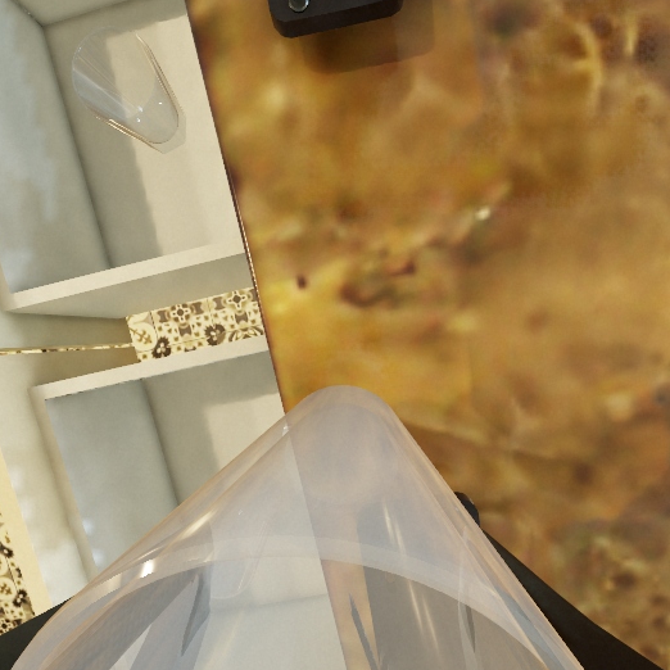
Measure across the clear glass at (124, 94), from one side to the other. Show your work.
Physical size: about 7.4 cm
Opposite edges: (91, 112), (163, 74)
Apparent size = sqrt((163 - 91)^2 + (112 - 74)^2) = 81 px
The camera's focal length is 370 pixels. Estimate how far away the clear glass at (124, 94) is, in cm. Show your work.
Distance = focal length * physical size / apparent size = 370 * 7.4 / 81 = 33.8 cm
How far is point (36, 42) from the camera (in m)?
0.39
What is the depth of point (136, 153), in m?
0.42
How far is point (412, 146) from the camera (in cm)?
21.4
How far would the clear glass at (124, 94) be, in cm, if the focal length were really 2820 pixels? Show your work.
Distance = focal length * physical size / apparent size = 2820 * 7.4 / 81 = 257.6 cm
